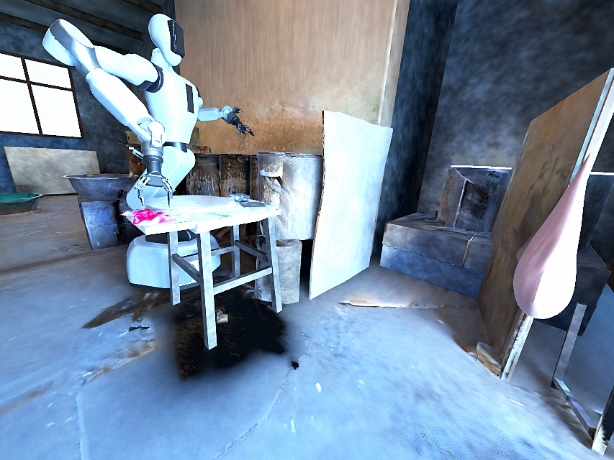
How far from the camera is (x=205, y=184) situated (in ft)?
7.66

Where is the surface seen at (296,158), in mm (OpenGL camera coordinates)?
(-73, 371, -1191)

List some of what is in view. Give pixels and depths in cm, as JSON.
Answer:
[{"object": "large round disc", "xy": [198, 203], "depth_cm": 101.8}]

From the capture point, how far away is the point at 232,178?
7.211 feet

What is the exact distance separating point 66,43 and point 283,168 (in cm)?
87.7

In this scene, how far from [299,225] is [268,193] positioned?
24.9 cm

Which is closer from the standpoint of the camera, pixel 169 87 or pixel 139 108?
pixel 139 108

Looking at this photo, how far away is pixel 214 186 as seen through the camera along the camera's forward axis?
2391mm

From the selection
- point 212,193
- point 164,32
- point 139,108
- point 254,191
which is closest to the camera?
point 139,108

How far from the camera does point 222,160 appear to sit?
2.19 meters

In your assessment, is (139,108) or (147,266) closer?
(139,108)

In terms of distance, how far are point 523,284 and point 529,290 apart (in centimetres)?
2.2

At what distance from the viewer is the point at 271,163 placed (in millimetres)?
1224

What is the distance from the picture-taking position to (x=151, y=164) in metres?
0.83

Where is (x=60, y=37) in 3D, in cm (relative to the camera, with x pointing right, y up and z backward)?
(-80.5, 62.1, -68.7)

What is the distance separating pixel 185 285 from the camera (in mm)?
1364

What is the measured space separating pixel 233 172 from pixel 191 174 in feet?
1.63

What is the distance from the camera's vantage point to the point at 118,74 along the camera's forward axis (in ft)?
3.02
